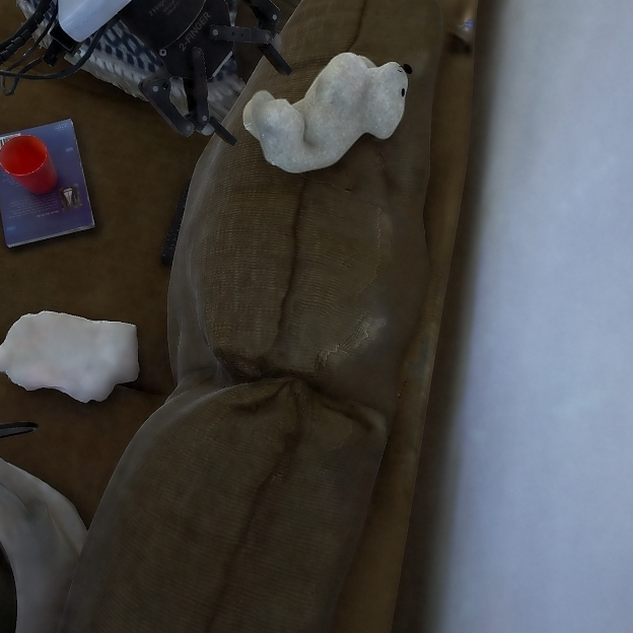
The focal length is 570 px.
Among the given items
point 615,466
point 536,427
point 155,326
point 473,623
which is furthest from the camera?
point 155,326

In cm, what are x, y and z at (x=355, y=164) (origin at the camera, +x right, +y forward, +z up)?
(4.3, 63.7, 16.9)

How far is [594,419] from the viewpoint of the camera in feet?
0.966

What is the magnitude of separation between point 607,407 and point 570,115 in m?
0.237

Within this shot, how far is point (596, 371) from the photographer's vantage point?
302mm

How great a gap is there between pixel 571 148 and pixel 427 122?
0.284m

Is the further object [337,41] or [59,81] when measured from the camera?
[59,81]

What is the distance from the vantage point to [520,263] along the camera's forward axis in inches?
18.70

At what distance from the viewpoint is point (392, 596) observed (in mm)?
544

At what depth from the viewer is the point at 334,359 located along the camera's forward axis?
0.558 meters

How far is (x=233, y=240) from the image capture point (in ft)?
2.088

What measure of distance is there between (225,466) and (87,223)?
660 mm

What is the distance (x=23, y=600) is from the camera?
0.597m

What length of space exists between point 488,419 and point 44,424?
718 mm

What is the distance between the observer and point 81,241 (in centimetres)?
102.3

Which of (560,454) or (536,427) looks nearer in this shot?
(560,454)

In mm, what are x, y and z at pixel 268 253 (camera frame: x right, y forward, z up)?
(-52, 611, 68)
